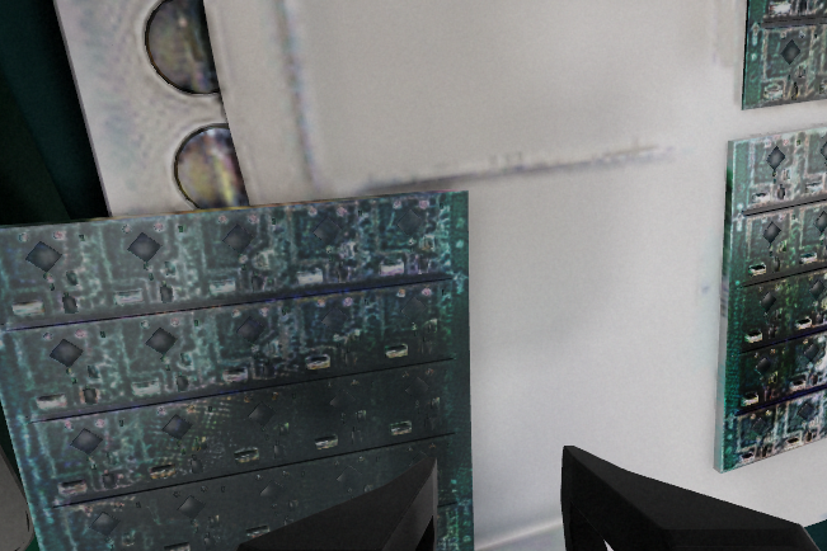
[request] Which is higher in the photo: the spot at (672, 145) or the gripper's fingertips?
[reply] the spot at (672, 145)
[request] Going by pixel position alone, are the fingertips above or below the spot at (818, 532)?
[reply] above
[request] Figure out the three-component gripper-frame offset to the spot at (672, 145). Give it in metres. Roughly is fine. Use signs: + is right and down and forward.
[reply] [0.05, -0.07, 0.07]
